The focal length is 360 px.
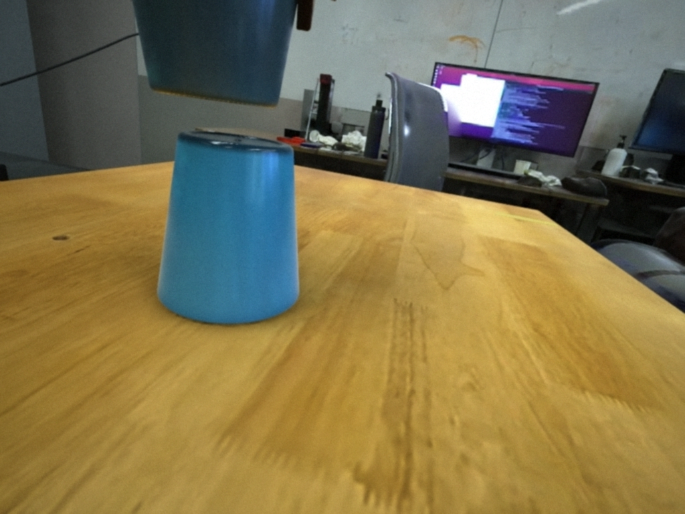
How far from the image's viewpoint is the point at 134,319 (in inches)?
6.59

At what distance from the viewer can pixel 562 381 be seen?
17.2cm

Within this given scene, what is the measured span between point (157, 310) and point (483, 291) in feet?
0.698

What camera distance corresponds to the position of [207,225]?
0.528 ft

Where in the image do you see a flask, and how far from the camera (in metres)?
(375, 115), 1.666 metres

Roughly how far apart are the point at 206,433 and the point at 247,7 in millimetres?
150

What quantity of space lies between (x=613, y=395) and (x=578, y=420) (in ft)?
0.117

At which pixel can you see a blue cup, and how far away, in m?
(237, 280), 0.169 m

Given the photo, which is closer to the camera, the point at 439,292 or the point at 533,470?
the point at 533,470

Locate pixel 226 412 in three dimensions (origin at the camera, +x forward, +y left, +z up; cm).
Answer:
(12.5, 4.1, -5.5)

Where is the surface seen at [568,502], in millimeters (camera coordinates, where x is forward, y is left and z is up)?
(113, -72, -78)

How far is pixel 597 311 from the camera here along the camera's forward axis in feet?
0.846

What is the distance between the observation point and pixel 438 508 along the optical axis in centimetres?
10.5

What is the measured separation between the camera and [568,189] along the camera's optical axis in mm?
1679

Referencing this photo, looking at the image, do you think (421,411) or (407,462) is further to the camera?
(421,411)

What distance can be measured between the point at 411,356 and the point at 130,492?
0.120 meters

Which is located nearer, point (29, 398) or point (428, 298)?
point (29, 398)

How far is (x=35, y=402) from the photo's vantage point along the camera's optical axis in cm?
11.8

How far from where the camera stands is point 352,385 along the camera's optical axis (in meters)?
0.148
